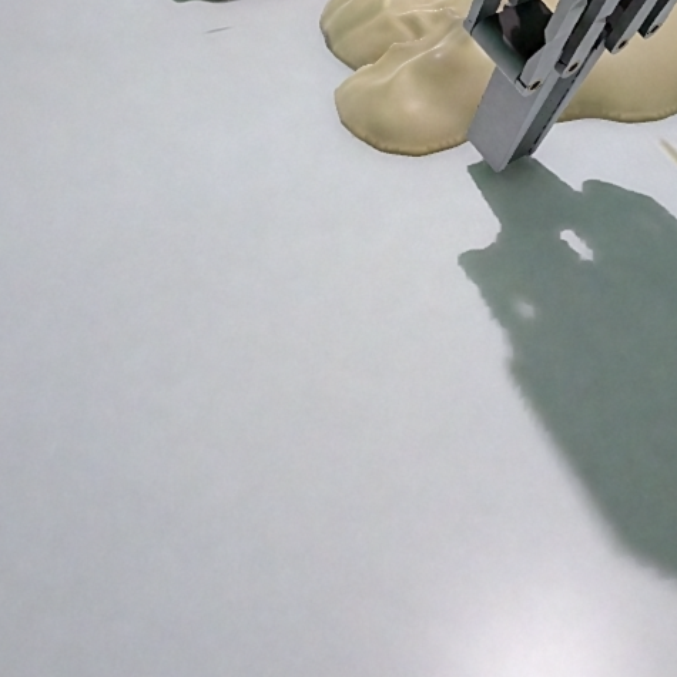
**Question:** So which is further, the surface at column 603, row 405 or the surface at column 429, row 47?
**Answer:** The surface at column 429, row 47 is further.

**Question:** What is the depth value of the surface at column 570, row 268? Round it.
**Answer:** Depth: 28 centimeters.

**Question:** Find the distance between the surface at column 559, row 133 and the camera. Round it.
**Answer:** It's roughly 35 centimeters from the lens.

**Question:** I need the actual distance from the surface at column 100, row 394 to the surface at column 498, row 223, not the on-screen one. Round it.
**Answer:** Just about 14 centimeters.

**Question:** The surface at column 100, row 394 is it farther from camera than the surface at column 515, row 476?
**Answer:** Yes

**Question:** Need depth of the surface at column 498, row 223 from the camera. Round it.
**Answer:** Its depth is about 30 centimeters.

**Question:** The surface at column 570, row 268 is how far from the surface at column 603, row 405? Round it.
**Answer:** Close to 6 centimeters.

**Question:** Straight-line distance, the surface at column 559, row 133 to the surface at column 515, row 476? Round it.
**Answer:** roughly 18 centimeters

